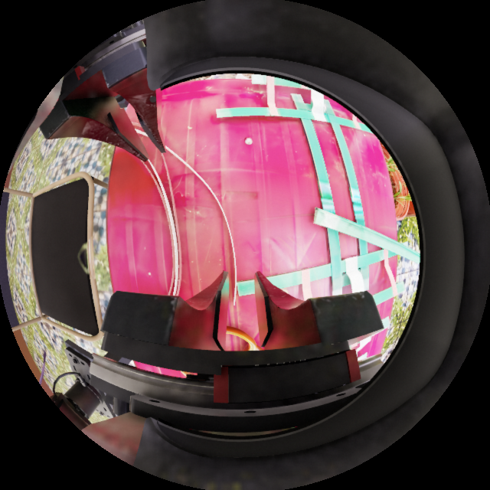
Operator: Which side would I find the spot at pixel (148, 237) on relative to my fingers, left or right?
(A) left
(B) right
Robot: A
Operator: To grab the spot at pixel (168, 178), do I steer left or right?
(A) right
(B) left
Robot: B
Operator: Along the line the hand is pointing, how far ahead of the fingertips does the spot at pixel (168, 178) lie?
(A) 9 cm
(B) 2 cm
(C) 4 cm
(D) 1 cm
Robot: A
